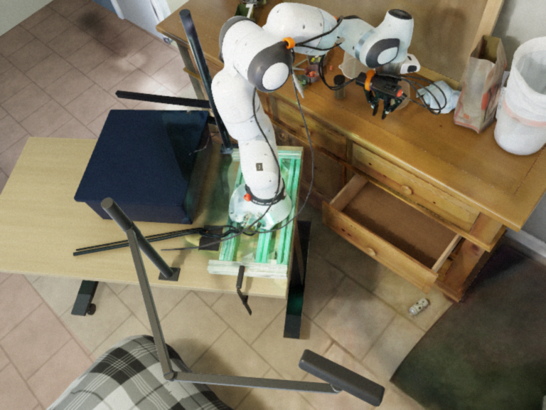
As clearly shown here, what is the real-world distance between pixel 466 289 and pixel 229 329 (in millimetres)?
1148

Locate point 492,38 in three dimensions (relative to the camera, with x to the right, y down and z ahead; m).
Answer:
(0.708, -0.536, 1.440)

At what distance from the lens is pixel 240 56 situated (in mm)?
1002

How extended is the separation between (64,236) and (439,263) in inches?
56.20

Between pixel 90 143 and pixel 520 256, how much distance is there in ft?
6.854

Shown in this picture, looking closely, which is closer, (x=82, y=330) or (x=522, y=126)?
(x=522, y=126)

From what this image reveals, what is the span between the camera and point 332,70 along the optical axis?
1.815 meters

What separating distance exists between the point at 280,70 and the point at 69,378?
1953mm

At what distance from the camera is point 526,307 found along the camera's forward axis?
6.837 ft

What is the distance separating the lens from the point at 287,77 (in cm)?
101.8

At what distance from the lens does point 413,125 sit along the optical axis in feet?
5.321

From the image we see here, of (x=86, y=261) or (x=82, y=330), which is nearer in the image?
(x=86, y=261)

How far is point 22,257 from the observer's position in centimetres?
165.8

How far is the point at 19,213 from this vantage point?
1758 millimetres

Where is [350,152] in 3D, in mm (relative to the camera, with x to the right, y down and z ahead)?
(317, -215, 1835)

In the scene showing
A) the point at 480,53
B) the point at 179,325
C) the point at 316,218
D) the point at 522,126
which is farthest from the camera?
the point at 316,218

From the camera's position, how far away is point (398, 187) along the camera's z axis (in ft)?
5.769
